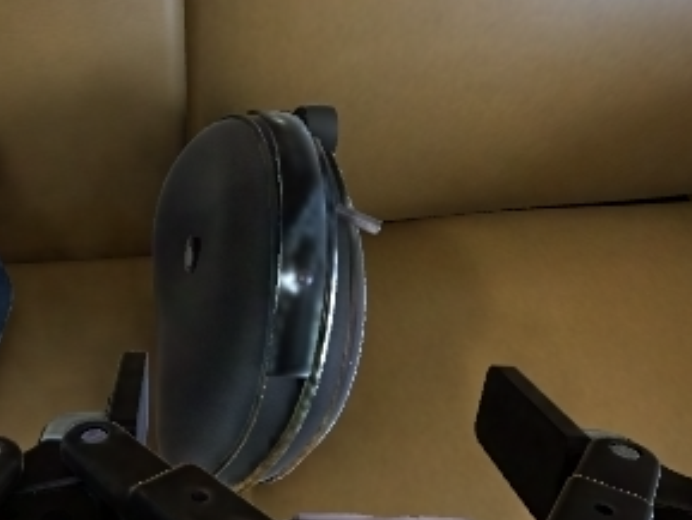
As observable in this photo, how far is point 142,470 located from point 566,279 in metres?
0.534

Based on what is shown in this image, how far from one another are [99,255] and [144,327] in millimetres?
97

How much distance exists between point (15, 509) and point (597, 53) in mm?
485

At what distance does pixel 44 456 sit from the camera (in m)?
0.100

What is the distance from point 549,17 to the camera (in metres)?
0.450

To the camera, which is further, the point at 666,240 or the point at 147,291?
the point at 666,240

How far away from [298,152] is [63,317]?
0.876ft

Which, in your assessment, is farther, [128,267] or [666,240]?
[666,240]

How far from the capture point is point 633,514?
98mm

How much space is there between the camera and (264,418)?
326 mm

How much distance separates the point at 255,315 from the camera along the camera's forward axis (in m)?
0.307

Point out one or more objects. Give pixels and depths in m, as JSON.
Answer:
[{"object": "black oval case", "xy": [235, 329], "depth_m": 0.309}]

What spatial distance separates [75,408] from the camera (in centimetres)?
41.6

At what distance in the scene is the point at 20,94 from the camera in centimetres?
37.1

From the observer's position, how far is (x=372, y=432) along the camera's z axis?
1.487ft

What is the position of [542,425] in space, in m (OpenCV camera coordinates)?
(0.040, 0.037, 0.140)

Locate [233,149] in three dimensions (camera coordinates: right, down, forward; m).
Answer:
(-0.068, -0.062, 0.349)
